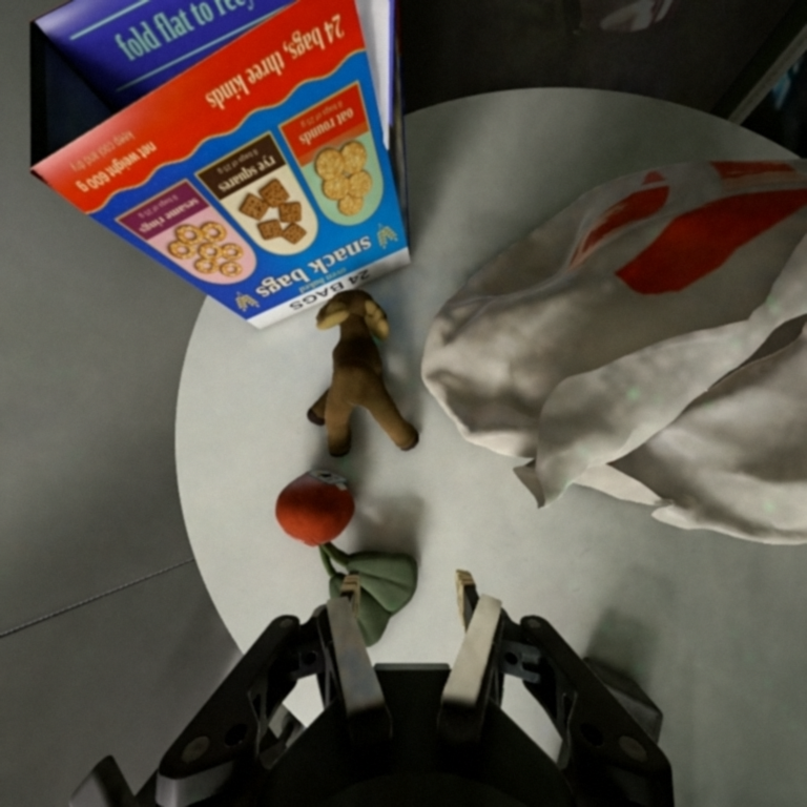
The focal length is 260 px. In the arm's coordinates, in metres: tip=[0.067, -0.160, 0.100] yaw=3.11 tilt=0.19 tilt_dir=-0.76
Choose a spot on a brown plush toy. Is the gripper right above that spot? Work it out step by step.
Brown plush toy: pixel (364, 318)
Where the gripper would land: (422, 531)
Gap right in the picture ≈ -0.064 m
Gap up in the picture ≈ 0.246 m
Picture right, in the arm's axes = (cos(yaw), sin(yaw)) = (cos(3.11), sin(3.11)) = (-1.000, 0.032)
Picture up, in the arm's axes = (-sin(yaw), cos(yaw)) = (-0.032, -1.000)
Move = gap right × picture right + gap up × picture up = -0.064 × (-1.000, 0.032) + 0.246 × (-0.032, -1.000) = (0.056, -0.248) m
New position = tip + move = (0.067, -0.160) + (0.056, -0.248) = (0.123, -0.408) m
Length of the move = √(0.056² + (-0.248)²) = 0.254 m
Lined up (within 0.02 m)? 0.254 ≥ 0.02, so no
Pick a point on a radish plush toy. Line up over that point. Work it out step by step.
Radish plush toy: pixel (317, 517)
Where the gripper would land: (422, 531)
Gap right in the picture ≈ -0.097 m
Gap up in the picture ≈ 0.025 m
Picture right, in the arm's axes = (cos(yaw), sin(yaw)) = (cos(3.11), sin(3.11)) = (-1.000, 0.032)
Picture up, in the arm's axes = (-sin(yaw), cos(yaw)) = (-0.032, -1.000)
Move = gap right × picture right + gap up × picture up = -0.097 × (-1.000, 0.032) + 0.025 × (-0.032, -1.000) = (0.096, -0.028) m
New position = tip + move = (0.067, -0.160) + (0.096, -0.028) = (0.163, -0.188) m
Length of the move = √(0.096² + (-0.028)²) = 0.100 m
Lined up before the move (within 0.02 m)? 0.100 ≥ 0.02, so no
